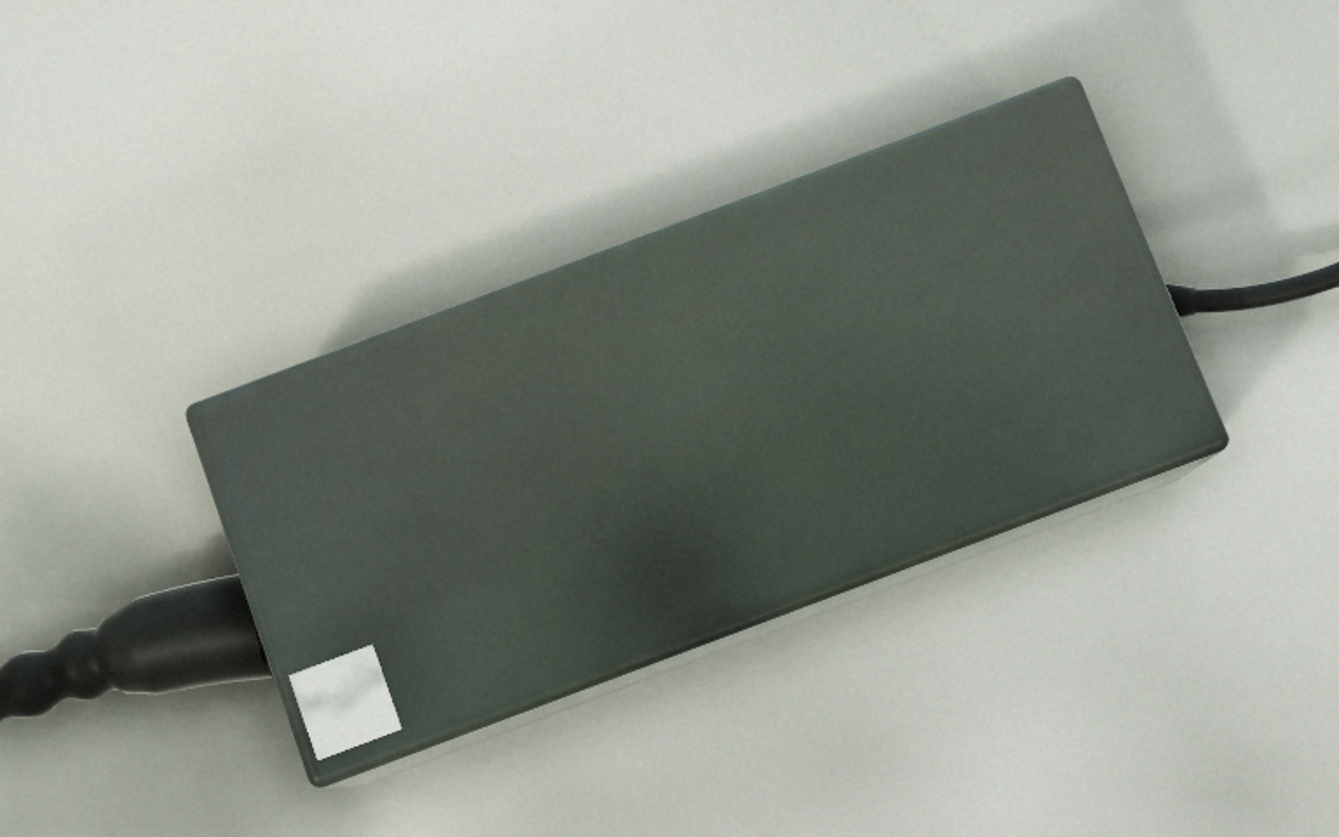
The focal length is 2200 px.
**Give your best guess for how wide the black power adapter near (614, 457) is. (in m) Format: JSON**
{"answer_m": 0.047}

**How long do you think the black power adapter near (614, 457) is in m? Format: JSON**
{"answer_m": 0.109}

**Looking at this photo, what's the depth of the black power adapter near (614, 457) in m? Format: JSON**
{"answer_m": 0.248}

